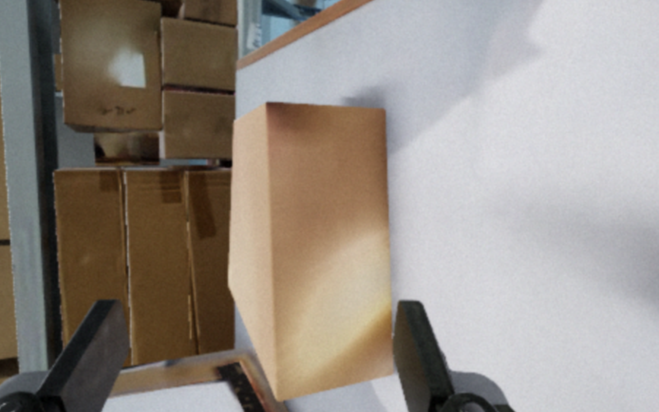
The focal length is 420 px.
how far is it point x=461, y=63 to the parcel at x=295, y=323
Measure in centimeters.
That's roughly 17.2 centimeters.
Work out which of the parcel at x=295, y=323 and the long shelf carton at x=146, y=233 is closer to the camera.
That's the parcel.
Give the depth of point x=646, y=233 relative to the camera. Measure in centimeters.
It's about 15.7 centimeters away.
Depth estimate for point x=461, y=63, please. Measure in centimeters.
The camera is 22.8 centimeters from point x=461, y=63.
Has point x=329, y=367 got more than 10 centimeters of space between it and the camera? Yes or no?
Yes.
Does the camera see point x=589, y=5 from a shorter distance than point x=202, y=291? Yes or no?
Yes.
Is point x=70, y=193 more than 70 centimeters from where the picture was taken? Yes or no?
Yes.
